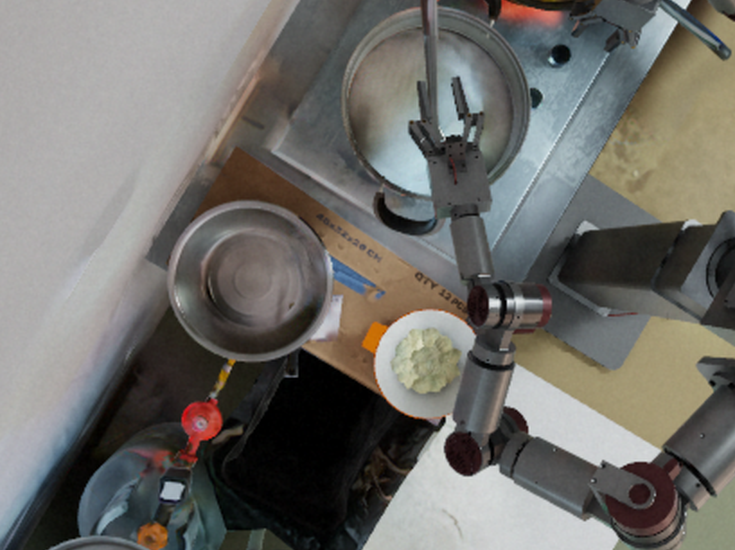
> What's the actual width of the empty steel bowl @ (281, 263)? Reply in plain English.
The empty steel bowl @ (281, 263): about 0.27 meters.
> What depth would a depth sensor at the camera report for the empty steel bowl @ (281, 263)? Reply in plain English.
The empty steel bowl @ (281, 263) sits about 1.73 meters away.
